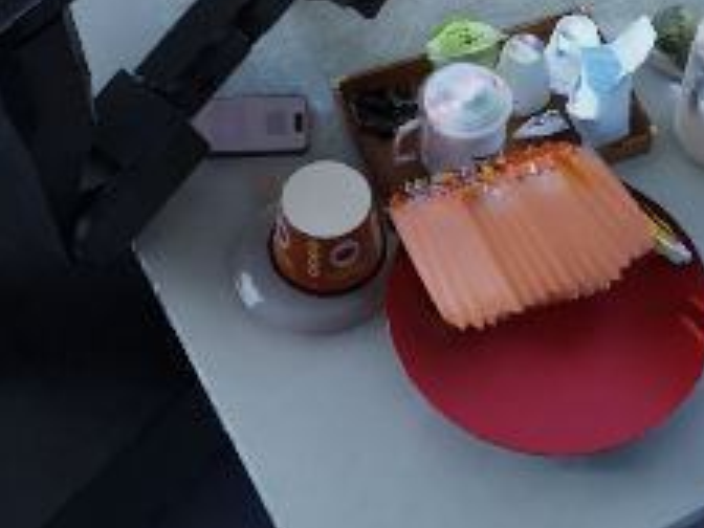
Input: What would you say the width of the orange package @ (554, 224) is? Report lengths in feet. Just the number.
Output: 0.7
